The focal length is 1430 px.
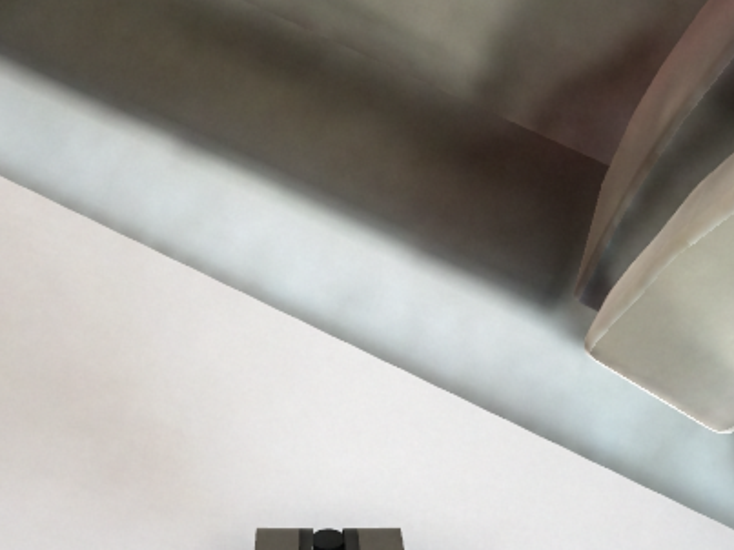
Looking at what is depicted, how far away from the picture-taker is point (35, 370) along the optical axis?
20.1cm

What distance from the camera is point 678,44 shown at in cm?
19.5

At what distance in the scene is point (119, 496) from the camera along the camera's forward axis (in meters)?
0.19

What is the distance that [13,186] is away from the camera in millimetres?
213

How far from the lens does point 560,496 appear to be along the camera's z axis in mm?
197

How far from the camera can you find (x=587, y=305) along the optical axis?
21.9 centimetres

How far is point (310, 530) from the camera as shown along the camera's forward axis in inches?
6.42

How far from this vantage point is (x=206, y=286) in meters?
0.21

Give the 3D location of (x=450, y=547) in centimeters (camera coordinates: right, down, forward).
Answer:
(1.1, 3.7, 19.3)

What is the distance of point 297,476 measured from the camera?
0.20 meters

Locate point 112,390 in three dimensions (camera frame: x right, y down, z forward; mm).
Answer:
(-36, 16, 201)

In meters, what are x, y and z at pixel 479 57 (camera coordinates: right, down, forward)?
(0.017, -0.033, 0.221)
